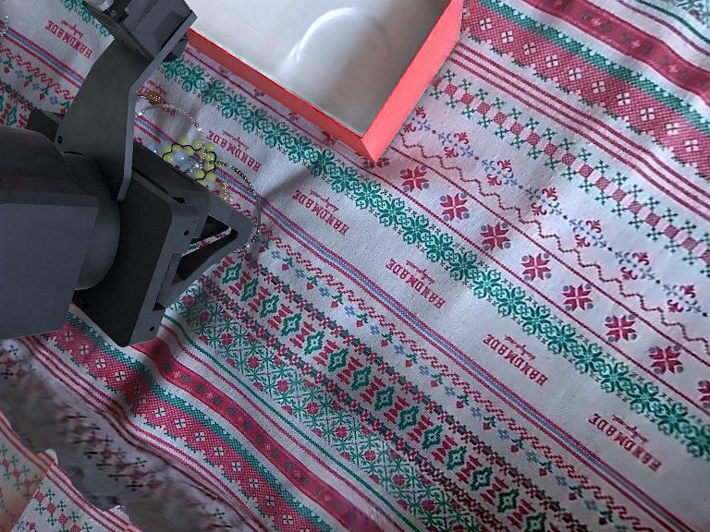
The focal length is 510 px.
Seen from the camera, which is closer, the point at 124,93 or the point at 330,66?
the point at 124,93

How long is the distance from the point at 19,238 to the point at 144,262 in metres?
0.045

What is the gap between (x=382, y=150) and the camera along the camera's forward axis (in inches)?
12.13

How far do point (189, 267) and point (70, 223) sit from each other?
9.1 centimetres

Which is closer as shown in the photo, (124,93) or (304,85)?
(124,93)

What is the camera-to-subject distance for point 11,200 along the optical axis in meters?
0.151

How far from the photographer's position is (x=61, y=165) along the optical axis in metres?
0.179

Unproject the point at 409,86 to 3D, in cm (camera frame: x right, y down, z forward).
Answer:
(2.9, -9.7, 27.3)

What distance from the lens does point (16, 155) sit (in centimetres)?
16.7

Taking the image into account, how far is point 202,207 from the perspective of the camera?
0.690 feet

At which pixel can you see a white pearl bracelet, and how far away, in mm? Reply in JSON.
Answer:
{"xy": [183, 112], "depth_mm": 330}

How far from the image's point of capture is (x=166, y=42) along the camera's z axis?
19.2 cm

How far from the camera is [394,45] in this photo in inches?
11.05

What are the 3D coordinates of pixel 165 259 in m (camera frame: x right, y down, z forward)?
(-0.073, -0.002, 0.195)

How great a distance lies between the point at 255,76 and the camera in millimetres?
282

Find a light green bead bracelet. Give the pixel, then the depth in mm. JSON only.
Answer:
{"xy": [165, 150], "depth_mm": 332}

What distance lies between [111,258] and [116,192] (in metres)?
0.027

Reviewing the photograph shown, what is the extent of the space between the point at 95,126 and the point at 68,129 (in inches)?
0.69
